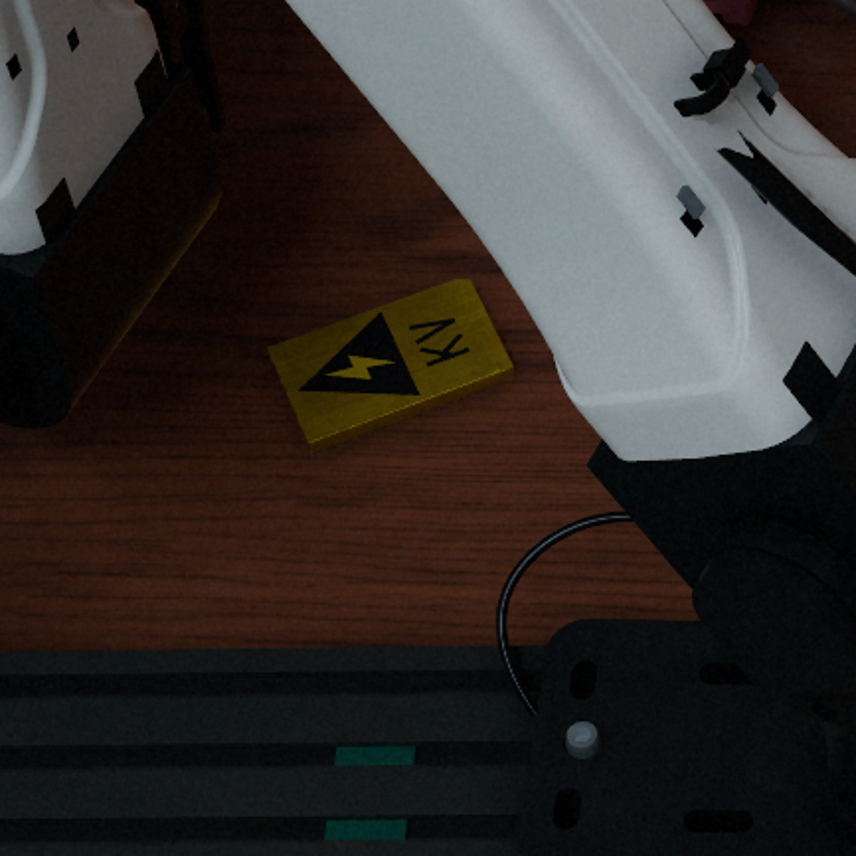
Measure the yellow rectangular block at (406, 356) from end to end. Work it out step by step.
Real span ≈ 5.8 cm
Opposite edges: (288, 401), (493, 324)
Span in pixels = √((493 − 288)² + (401 − 324)²) = 219 px
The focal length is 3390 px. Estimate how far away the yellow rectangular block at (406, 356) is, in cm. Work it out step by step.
Depth = focal length × real span / span in pixels = 3390 × 5.8 / 219 = 89.8 cm
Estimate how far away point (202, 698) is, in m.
0.81
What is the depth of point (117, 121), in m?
0.73
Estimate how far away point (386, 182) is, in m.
0.95
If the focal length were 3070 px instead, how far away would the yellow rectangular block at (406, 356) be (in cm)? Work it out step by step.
Depth = focal length × real span / span in pixels = 3070 × 5.8 / 219 = 81.3 cm
